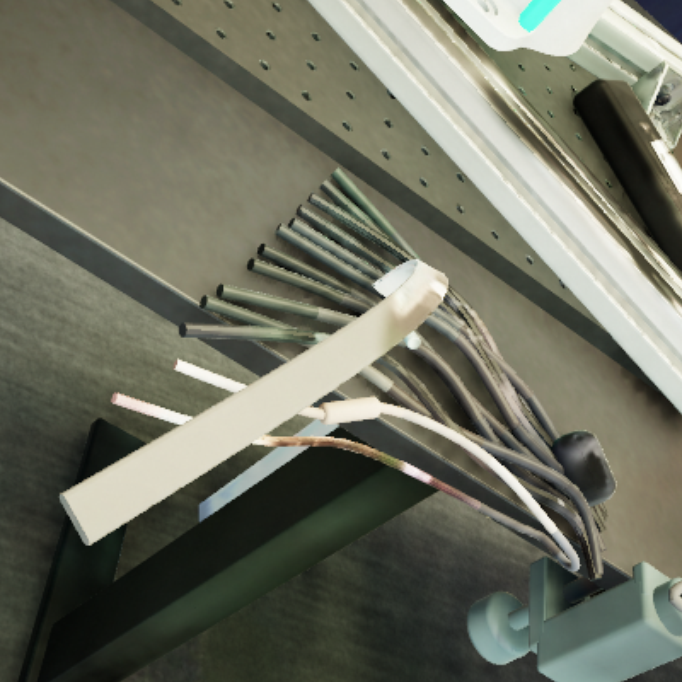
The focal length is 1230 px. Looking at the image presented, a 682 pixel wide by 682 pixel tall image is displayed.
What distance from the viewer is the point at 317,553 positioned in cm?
102.4

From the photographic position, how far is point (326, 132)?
1.917 ft

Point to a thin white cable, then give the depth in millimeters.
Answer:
[350, 406], 454 millimeters

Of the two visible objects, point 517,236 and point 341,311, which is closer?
point 341,311

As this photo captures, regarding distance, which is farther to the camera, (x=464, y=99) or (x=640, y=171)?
(x=640, y=171)

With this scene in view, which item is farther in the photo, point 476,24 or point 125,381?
point 125,381

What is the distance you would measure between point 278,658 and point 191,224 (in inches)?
44.14

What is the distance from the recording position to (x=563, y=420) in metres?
0.616

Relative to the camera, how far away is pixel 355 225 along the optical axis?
1.866ft

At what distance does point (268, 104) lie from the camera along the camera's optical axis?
57.5cm

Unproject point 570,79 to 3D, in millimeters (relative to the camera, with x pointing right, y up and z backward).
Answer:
(152, 173, -816)

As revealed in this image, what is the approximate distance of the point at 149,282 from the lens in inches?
18.57

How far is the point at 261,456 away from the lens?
1694 millimetres

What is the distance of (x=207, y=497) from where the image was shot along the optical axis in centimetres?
158.9

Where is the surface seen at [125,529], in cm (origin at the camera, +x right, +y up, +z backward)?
(-24.9, -21.8, -142.8)

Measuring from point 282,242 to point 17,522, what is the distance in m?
0.944

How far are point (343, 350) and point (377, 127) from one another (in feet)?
0.724

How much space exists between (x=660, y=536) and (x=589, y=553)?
8.0cm
